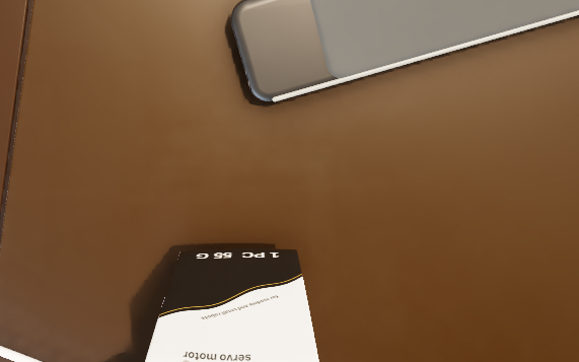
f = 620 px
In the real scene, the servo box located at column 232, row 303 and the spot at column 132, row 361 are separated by 8.8 centimetres, point to point.
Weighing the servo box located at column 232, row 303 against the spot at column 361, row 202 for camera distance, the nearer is the servo box located at column 232, row 303.
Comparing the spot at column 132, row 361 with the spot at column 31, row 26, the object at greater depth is the spot at column 132, row 361.
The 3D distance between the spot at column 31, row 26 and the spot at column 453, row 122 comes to 13.6 centimetres.
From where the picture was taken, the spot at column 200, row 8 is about 18.8 centimetres away.
